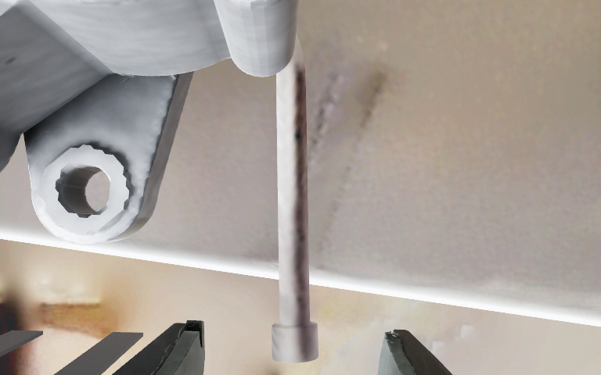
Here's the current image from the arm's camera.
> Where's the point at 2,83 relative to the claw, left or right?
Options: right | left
left
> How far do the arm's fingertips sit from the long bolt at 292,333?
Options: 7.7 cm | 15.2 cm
7.7 cm
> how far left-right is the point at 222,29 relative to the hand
Left: 1.6 cm
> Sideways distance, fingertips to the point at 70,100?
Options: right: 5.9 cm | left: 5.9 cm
left: 5.9 cm
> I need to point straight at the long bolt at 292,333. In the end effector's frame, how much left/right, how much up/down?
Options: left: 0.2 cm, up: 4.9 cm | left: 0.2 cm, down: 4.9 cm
left: 0.2 cm, down: 4.9 cm
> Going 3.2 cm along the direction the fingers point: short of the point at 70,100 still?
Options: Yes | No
Yes
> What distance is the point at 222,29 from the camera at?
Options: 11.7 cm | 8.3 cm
11.7 cm
